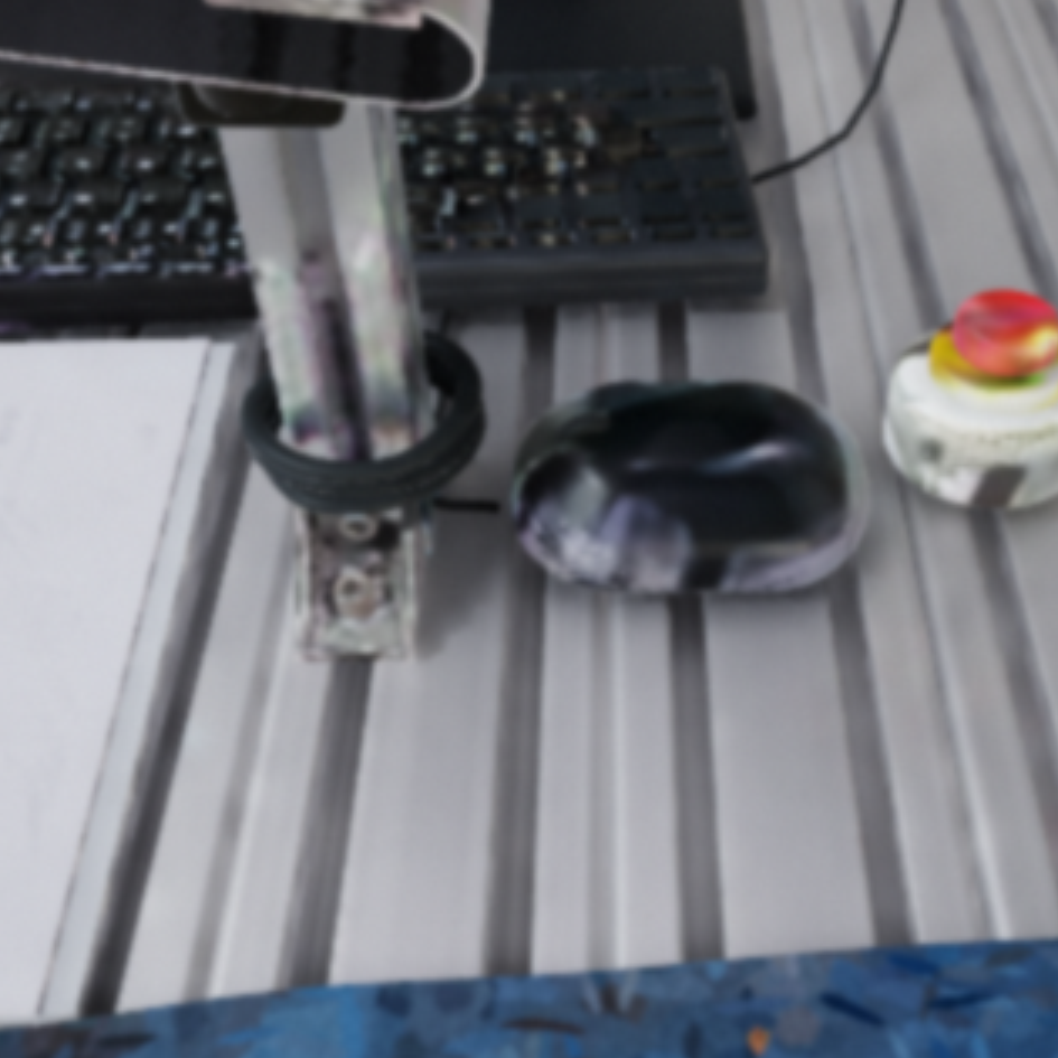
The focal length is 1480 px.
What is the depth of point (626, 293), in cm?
44.5
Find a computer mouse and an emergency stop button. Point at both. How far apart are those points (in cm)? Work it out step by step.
Computer mouse: at (754, 485), depth: about 35.6 cm
Emergency stop button: at (1016, 377), depth: about 38.1 cm
Gap in the image plane: about 7.3 cm
Depth gap = 38.1 - 35.6 = 2.5 cm
Straight-line distance = sqrt(gap in the image plane^2 + depth gap^2) = sqrt(7.3^2 + 2.5^2) = 7.7 cm
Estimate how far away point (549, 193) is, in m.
0.457
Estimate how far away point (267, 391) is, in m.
0.357
